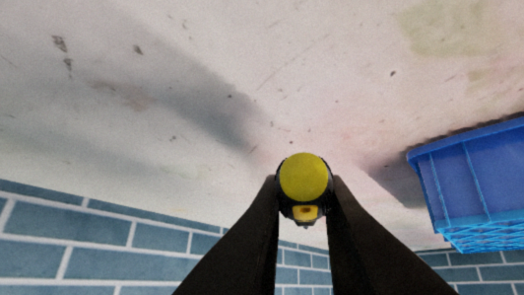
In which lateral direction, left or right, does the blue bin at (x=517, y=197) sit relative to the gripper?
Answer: right
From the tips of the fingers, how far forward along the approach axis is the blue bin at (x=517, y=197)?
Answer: 17 mm
